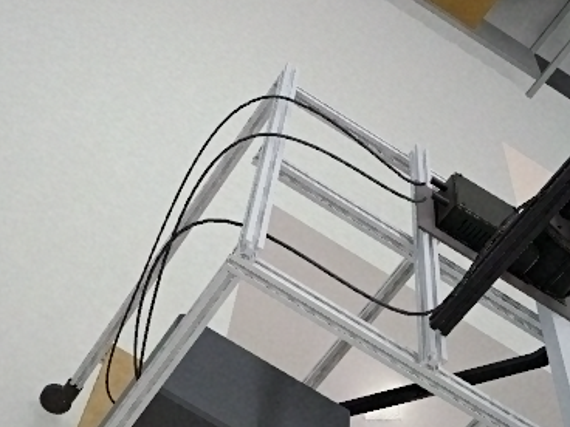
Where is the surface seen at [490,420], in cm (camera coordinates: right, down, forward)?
(20.2, 20.4, 108.8)

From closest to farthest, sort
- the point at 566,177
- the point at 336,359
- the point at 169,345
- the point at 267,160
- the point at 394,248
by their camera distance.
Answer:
the point at 566,177 < the point at 169,345 < the point at 267,160 < the point at 394,248 < the point at 336,359

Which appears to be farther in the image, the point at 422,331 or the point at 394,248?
the point at 394,248

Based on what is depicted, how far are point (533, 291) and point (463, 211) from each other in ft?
0.426

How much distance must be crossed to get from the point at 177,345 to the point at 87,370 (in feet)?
2.178

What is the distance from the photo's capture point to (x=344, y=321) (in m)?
1.045

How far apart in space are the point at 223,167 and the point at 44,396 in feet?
1.681

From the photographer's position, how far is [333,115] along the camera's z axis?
4.806 ft

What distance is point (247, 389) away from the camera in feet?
4.162

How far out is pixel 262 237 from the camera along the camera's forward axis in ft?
3.392

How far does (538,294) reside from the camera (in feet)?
4.263

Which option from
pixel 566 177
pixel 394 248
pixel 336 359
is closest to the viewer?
pixel 566 177

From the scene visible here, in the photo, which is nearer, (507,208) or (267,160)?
(267,160)

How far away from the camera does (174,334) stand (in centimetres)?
107.5

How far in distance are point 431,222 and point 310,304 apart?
29.7 centimetres

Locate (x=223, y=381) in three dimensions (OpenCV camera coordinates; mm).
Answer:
(-71, 194, 1254)

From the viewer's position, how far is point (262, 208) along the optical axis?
3.593 feet

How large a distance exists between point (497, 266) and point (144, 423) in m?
0.428

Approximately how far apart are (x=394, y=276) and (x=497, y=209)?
0.285 metres

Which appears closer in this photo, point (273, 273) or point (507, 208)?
point (273, 273)

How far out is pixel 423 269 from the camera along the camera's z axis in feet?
3.917

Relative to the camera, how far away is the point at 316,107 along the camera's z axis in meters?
1.462

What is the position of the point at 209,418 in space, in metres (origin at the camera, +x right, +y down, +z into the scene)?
(-0.083, 0.226, 1.192)
